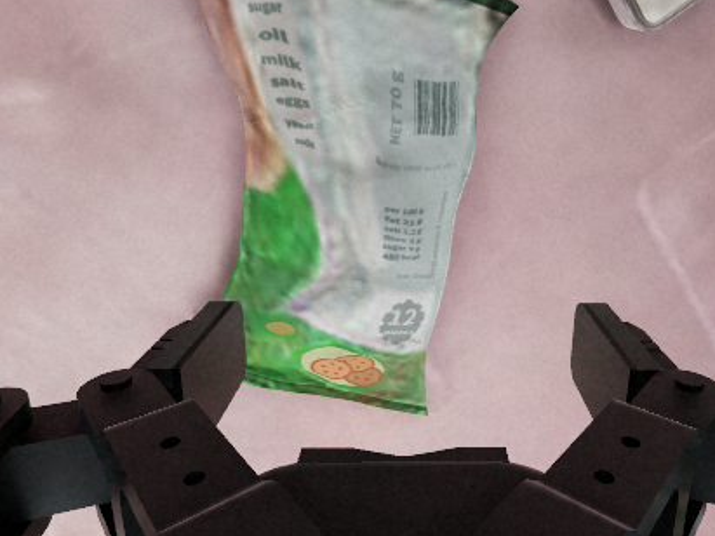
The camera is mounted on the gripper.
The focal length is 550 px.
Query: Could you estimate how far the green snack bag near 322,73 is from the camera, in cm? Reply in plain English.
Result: The green snack bag near 322,73 is at a depth of 19.0 centimeters.
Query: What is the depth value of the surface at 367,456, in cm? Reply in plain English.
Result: The distance from the camera to the surface at 367,456 is 8.4 centimeters.
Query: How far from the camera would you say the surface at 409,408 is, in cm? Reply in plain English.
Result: Measured from the camera, the surface at 409,408 is 26.9 centimeters away.
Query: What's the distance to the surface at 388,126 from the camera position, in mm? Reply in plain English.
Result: The range from the camera to the surface at 388,126 is 189 millimeters.
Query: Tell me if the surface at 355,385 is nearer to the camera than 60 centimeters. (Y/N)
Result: Y
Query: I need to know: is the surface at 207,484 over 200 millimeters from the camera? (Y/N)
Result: N
